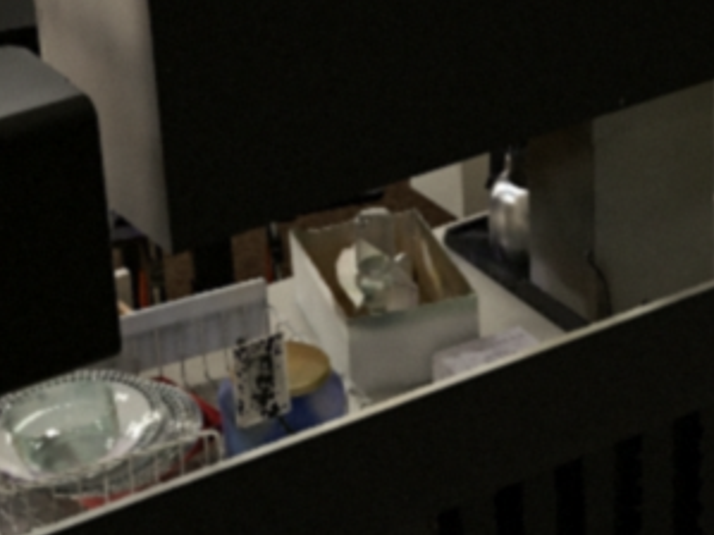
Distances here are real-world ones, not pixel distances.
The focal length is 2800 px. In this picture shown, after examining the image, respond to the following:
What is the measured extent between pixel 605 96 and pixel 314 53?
1.565 feet

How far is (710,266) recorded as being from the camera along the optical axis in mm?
4172

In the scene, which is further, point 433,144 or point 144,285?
point 144,285

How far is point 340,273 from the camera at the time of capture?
413.0cm

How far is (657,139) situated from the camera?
4.02 m

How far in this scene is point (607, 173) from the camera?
3.99m

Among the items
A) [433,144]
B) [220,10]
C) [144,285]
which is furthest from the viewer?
[144,285]

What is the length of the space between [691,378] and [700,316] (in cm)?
9.8

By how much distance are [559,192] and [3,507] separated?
92.1 centimetres

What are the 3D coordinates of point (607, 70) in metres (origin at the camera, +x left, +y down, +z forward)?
(-0.333, -0.262, 3.705)

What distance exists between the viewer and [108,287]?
3409 mm

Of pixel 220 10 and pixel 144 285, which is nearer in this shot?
pixel 220 10

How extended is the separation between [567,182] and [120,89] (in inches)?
34.03

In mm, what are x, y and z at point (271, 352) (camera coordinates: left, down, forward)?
(110, 109, 3595)

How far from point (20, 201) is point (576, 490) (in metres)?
1.07

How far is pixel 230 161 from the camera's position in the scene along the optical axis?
3.44 metres

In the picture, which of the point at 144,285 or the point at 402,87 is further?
the point at 144,285

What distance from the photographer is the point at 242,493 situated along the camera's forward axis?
364.8 centimetres

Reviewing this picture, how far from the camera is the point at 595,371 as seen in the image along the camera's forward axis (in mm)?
3908

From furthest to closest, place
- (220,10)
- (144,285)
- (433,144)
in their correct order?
1. (144,285)
2. (433,144)
3. (220,10)

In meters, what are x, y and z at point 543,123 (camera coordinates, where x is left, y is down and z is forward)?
(-0.245, -0.190, 3.680)

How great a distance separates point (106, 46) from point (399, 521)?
2.670ft

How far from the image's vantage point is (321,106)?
136.85 inches
